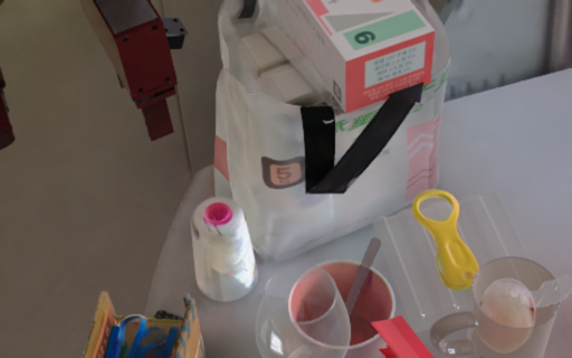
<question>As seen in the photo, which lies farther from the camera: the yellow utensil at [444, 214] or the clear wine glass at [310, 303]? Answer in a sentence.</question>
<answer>The yellow utensil sits farther back.</answer>
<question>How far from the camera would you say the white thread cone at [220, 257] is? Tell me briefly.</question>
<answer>About 1.023 m.</answer>
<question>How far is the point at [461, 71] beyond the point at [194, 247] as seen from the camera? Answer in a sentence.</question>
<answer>Depth difference is 0.250 m.</answer>
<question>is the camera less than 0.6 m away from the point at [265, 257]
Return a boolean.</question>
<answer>false</answer>
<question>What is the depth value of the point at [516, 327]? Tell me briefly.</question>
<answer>Maybe 0.966 m.</answer>
